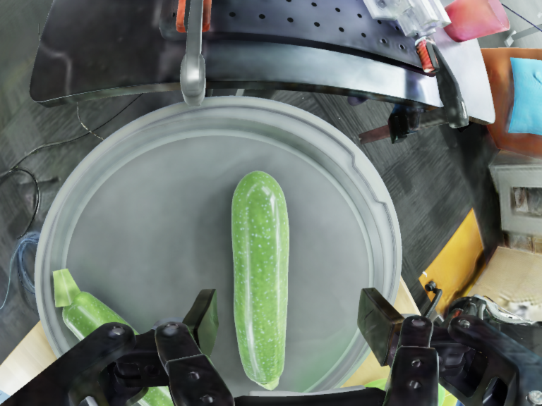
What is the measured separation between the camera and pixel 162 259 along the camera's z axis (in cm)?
18.7

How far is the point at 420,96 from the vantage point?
0.789 ft

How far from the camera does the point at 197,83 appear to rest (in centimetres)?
14.4

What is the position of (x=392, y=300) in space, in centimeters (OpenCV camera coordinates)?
(12.4, 10.0, 23.2)

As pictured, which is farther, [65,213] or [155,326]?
[65,213]

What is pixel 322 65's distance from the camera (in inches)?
8.25

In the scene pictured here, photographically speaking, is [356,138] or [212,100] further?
[356,138]

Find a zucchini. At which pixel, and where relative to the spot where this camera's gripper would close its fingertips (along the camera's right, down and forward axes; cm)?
(263, 224), offset (-1.4, -3.7, 4.0)

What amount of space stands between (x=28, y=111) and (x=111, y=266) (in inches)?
44.94

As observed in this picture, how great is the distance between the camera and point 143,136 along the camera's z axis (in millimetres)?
174

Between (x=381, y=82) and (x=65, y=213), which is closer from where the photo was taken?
(x=65, y=213)

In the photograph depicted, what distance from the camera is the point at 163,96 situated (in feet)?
2.839

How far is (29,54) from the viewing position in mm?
674

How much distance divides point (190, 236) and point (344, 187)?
0.135m

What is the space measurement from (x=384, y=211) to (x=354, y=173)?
1.89 inches

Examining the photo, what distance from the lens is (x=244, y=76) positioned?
19.4 cm

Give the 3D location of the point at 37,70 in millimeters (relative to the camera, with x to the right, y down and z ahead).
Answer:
(-213, -121, 145)

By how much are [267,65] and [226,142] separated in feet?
0.251
